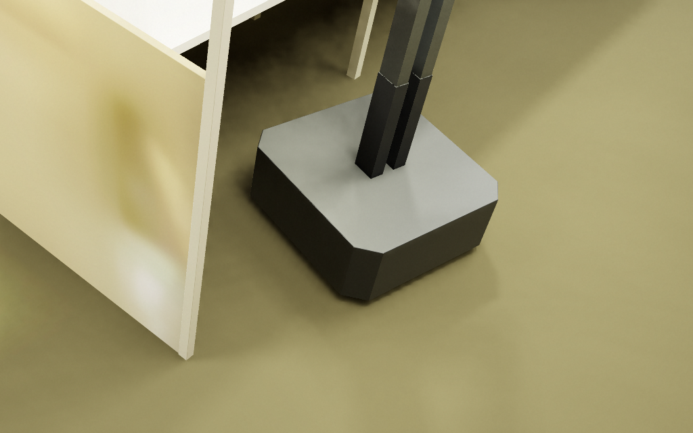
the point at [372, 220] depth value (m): 2.61
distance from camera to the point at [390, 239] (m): 2.57
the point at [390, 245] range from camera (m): 2.55
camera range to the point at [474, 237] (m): 2.87
